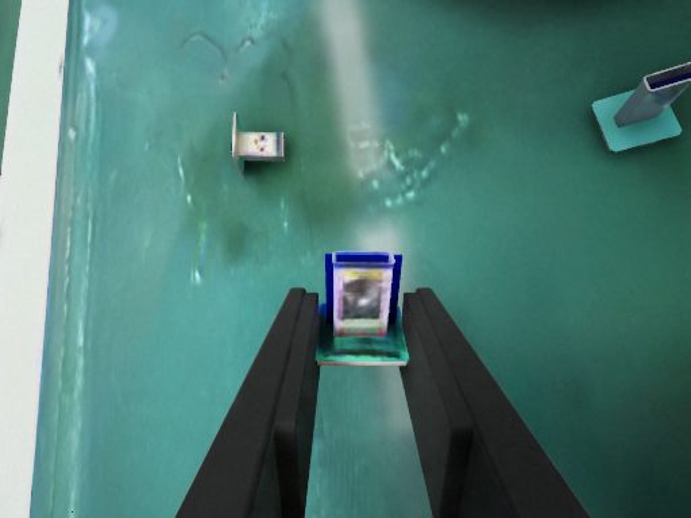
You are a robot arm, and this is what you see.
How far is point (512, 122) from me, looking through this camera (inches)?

5.4 in

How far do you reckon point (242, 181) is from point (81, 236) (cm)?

10.1 cm

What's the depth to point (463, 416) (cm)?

4.7 cm

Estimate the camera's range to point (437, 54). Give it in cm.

15.3 cm

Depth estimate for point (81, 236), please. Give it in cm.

18.8 cm

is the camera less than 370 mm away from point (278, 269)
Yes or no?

Yes

